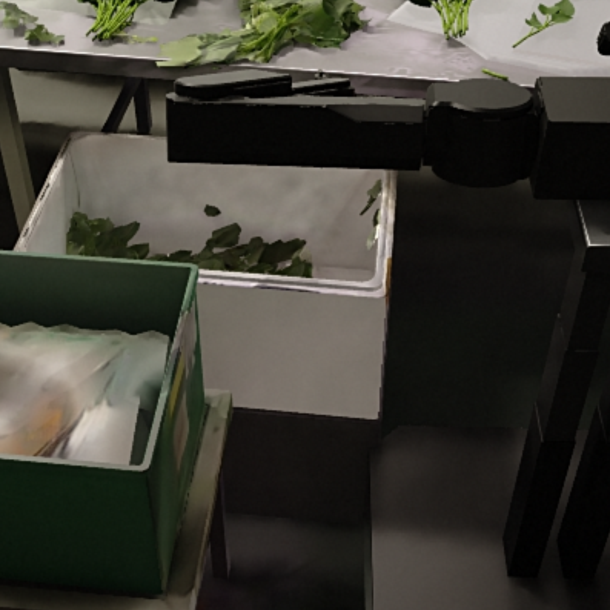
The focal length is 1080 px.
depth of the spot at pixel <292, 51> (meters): 2.01
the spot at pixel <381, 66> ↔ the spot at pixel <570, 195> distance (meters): 0.66
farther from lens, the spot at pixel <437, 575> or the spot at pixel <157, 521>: spot at pixel <437, 575>
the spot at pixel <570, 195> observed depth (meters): 1.41
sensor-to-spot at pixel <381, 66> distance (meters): 1.97
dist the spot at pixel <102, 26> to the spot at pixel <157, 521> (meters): 1.05
